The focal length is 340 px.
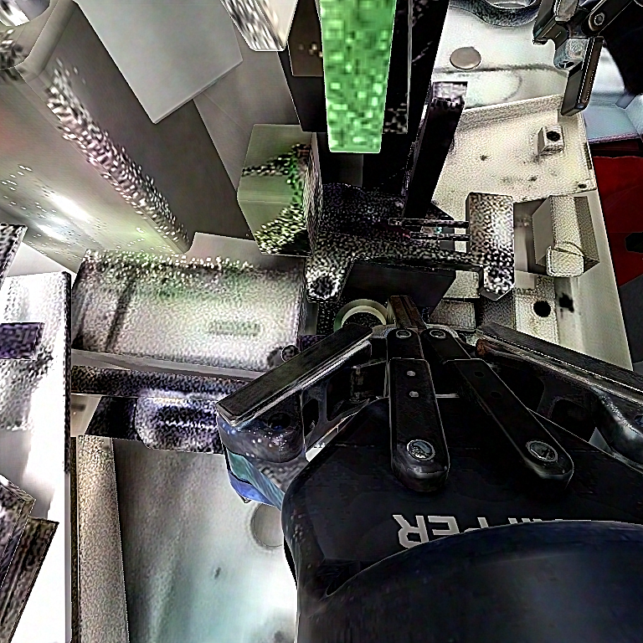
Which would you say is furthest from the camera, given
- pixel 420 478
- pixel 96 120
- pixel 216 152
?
pixel 216 152

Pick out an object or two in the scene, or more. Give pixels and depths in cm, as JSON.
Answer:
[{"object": "cream ring", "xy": [339, 318], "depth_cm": 18.5}]

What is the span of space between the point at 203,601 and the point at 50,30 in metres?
0.263

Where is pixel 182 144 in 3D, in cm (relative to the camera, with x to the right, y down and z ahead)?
(-5.6, -7.1, 13.5)

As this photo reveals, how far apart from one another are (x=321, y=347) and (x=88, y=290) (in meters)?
0.110

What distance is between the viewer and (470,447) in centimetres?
8.0

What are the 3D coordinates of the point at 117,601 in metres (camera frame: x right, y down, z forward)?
(-0.116, 0.159, 0.192)

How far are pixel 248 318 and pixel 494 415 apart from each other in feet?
0.307

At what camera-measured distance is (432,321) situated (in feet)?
0.743

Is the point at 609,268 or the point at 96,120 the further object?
the point at 609,268

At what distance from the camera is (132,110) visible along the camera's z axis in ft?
0.350

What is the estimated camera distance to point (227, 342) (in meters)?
0.134

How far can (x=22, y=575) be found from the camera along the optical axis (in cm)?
10.4

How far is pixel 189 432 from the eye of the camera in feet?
0.475

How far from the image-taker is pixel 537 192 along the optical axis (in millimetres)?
227

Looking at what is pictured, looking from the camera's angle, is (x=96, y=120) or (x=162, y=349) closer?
(x=96, y=120)

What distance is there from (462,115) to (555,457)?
26.7 centimetres

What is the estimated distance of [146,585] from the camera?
0.673 feet
